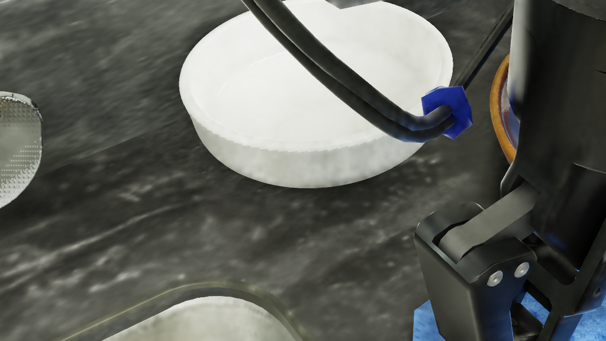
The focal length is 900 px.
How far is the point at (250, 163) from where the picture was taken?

about 420 millimeters

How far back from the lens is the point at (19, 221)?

about 457 millimeters

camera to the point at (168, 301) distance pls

about 414 millimeters

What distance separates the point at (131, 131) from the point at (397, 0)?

about 183 millimeters

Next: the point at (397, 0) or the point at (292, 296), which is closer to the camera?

the point at (292, 296)

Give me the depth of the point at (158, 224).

about 446 millimeters

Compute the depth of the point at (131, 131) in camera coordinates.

about 502 millimeters

